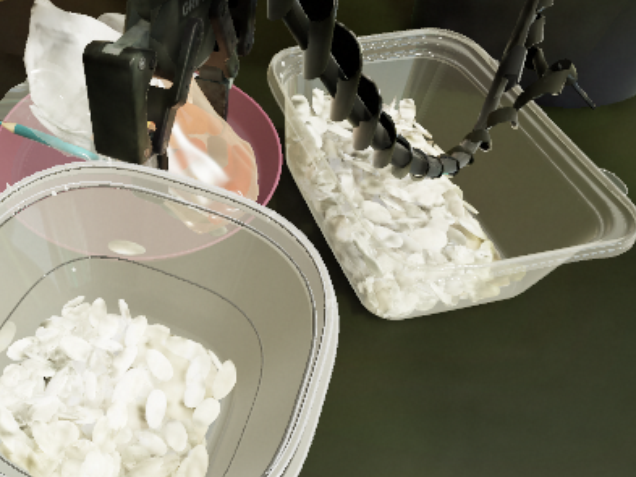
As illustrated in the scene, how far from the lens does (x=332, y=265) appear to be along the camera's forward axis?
0.376m

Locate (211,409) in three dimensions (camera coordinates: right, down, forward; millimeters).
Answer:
(-52, 82, 285)

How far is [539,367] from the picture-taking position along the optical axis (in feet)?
1.187

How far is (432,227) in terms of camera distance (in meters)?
0.389

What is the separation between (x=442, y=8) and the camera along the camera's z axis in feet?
1.634

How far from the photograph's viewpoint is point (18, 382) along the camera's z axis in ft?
0.823

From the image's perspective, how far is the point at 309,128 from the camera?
0.382m

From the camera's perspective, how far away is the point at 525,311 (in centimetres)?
38.5

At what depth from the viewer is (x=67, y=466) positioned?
236mm

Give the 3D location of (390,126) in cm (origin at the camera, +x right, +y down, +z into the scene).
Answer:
(1.6, -2.9, 17.6)

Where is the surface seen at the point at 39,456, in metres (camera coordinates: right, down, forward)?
(-0.117, 0.095, 0.234)

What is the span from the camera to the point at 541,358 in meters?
0.366
